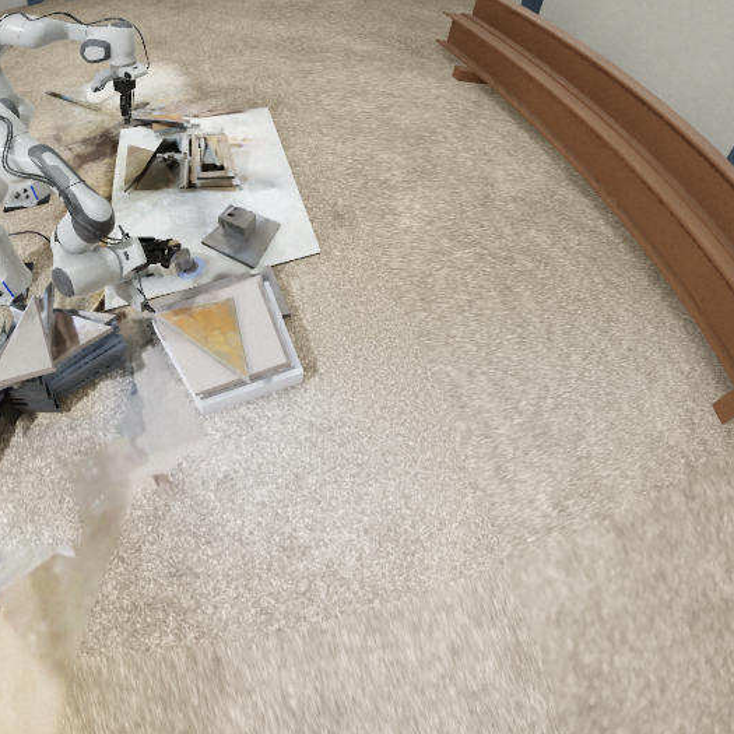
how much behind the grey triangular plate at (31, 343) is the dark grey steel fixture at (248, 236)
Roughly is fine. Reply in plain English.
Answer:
The distance from the camera to the dark grey steel fixture at (248, 236) exceeds that to the grey triangular plate at (31, 343) by 54 cm.
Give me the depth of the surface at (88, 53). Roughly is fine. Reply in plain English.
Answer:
The surface at (88, 53) lies at roughly 103 cm from the camera.
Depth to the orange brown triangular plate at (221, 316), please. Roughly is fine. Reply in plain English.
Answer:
The orange brown triangular plate at (221, 316) lies at roughly 115 cm from the camera.
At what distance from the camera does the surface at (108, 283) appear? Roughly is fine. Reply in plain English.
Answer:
From the lens, the surface at (108, 283) is about 89 cm away.
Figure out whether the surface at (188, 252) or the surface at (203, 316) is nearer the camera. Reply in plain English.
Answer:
The surface at (203, 316) and the surface at (188, 252) differ in depth, and the closer of them is the surface at (203, 316).
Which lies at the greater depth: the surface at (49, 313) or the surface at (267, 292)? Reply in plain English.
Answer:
Between the surface at (49, 313) and the surface at (267, 292), the object deeper in the scene is the surface at (267, 292).
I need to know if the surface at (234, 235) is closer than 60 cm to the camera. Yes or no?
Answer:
no
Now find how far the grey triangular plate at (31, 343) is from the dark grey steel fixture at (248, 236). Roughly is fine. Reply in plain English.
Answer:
distance from the dark grey steel fixture at (248, 236) to the grey triangular plate at (31, 343) is roughly 77 cm
